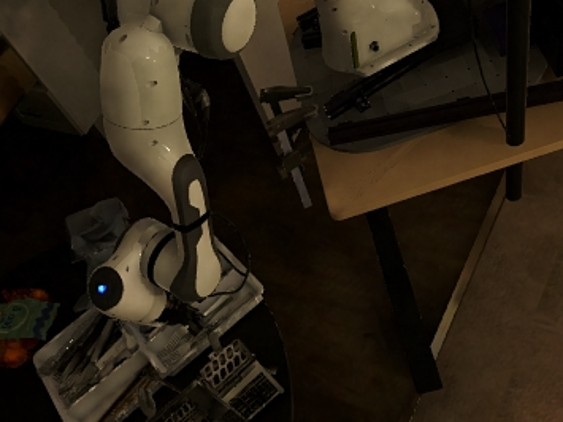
Between the spot at pixel x=446, y=99 and the spot at pixel x=68, y=294, the lens is nearest to the spot at pixel x=446, y=99.
Out of the spot at pixel x=191, y=162 and the spot at pixel x=427, y=203, closest to the camera is the spot at pixel x=191, y=162.
The range from the camera to the spot at pixel x=425, y=284 is 1.98 m.
When the spot at pixel x=240, y=99 and the spot at pixel x=338, y=140 are compared by camera distance, the farther is the spot at pixel x=240, y=99.
In the real scene, the spot at pixel x=240, y=99 and the spot at pixel x=68, y=294 are separated by 1.62 m, point to point.
